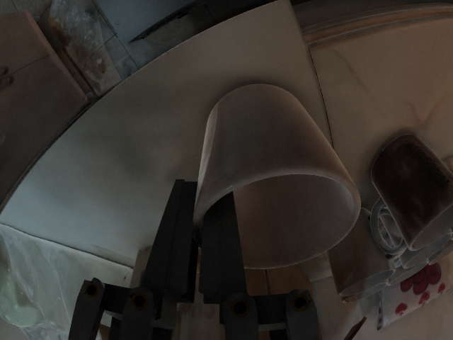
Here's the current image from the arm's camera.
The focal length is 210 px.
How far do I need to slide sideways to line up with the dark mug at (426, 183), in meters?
Right 0.180 m

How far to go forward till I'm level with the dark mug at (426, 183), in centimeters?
0.9 cm

